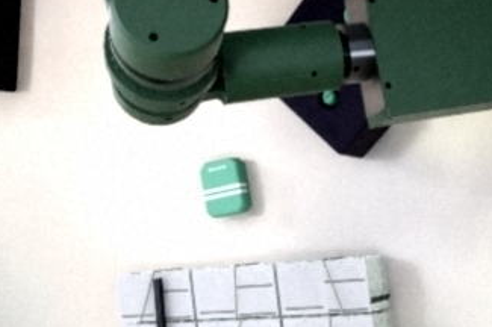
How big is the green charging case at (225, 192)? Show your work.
Actual span: about 5.5 cm
Edges: (220, 159), (230, 216)
Apparent span = sqrt((230 - 220)^2 + (216 - 159)^2) = 58 px
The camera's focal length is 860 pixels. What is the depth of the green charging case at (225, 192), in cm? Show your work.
Distance = focal length * actual span / apparent span = 860 * 5.5 / 58 = 81.6 cm
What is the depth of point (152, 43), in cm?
39.6
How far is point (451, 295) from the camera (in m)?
0.75
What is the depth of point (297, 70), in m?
0.51
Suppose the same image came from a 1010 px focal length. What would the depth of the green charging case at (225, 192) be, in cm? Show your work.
Distance = focal length * actual span / apparent span = 1010 * 5.5 / 58 = 95.8 cm
